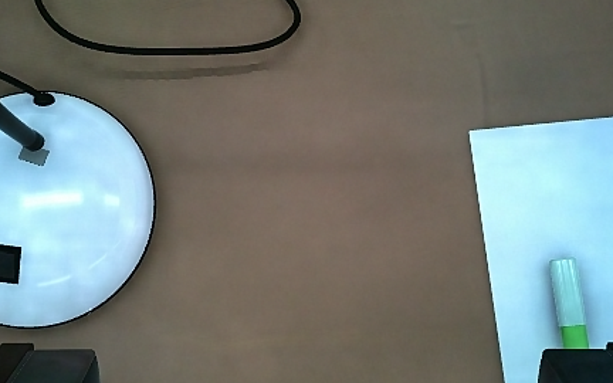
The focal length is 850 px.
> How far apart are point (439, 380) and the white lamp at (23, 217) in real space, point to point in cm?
25.4
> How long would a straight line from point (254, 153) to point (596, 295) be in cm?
22.0
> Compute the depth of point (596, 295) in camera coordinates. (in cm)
50.8
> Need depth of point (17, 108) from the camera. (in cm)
49.3
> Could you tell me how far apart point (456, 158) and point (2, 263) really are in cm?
27.1
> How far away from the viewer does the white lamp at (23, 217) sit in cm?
46.8
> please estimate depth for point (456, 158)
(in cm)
52.3
